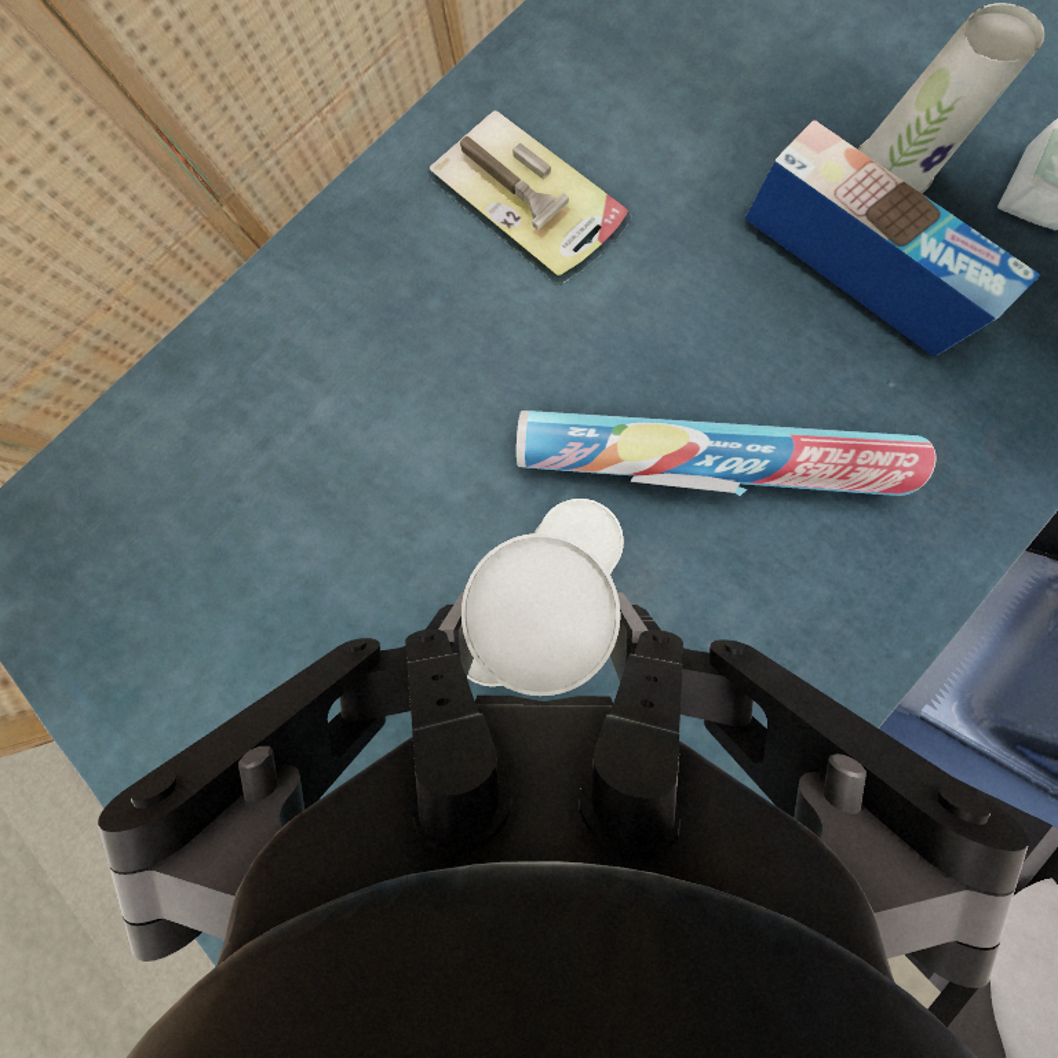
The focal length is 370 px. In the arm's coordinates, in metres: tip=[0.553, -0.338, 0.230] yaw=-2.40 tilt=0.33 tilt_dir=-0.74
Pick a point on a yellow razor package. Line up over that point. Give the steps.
Yellow razor package: pixel (537, 193)
Spot straight below the gripper: (547, 600)
Offset right in the image ≈ -0.005 m
Offset up in the image ≈ 0.369 m
Image right, in the arm's axes = (cos(yaw), sin(yaw)) = (cos(-2.40), sin(-2.40)) = (-0.737, -0.675)
Image up, in the arm's axes = (-sin(yaw), cos(yaw)) = (0.675, -0.737)
Move = offset right × image right + offset up × image up = -0.005 × (-0.737, -0.675) + 0.369 × (0.675, -0.737) = (0.253, -0.269) m
Goal = tip + move = (0.553, -0.338) + (0.253, -0.269) = (0.806, -0.607) m
Length of the move = √(0.253² + (-0.269)²) = 0.369 m
Lined up before moving (within 0.02 m)? 0.369 ≥ 0.02, so no
